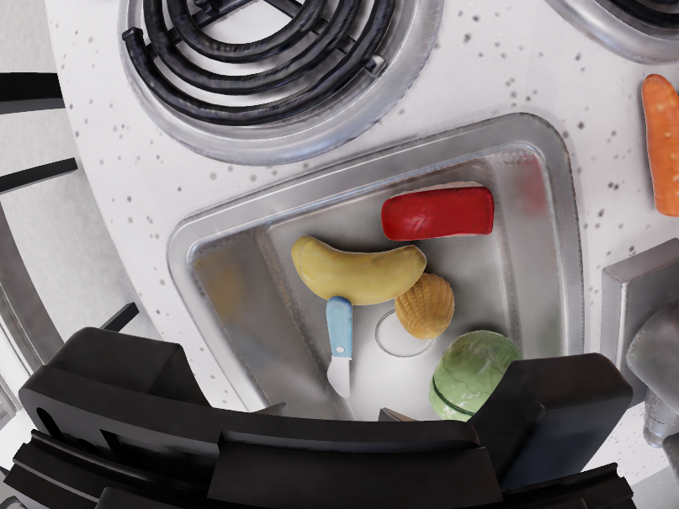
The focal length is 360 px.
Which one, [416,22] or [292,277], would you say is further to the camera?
[292,277]

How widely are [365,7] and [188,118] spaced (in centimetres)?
7.9

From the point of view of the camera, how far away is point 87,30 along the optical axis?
121mm

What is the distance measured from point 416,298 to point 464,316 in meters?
0.051

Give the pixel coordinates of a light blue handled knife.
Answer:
(341, 364)

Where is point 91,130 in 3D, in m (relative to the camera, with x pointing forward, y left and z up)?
(0.140, 0.120, 0.057)

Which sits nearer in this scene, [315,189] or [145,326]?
[315,189]

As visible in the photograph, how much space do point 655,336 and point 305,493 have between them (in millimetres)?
170

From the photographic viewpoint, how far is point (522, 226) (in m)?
0.169

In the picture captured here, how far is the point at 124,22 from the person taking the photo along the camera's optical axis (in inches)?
4.34

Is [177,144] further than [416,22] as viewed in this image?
Yes

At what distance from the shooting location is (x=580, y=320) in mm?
147

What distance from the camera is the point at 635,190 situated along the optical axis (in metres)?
0.124

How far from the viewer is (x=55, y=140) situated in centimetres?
77.4

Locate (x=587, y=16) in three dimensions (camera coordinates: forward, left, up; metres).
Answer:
(0.094, -0.095, 0.089)

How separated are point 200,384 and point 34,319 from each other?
0.162 meters

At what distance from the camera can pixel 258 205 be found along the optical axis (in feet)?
0.465

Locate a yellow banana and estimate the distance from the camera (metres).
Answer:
(355, 278), 0.194 metres

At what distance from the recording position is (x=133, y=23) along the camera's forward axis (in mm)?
113
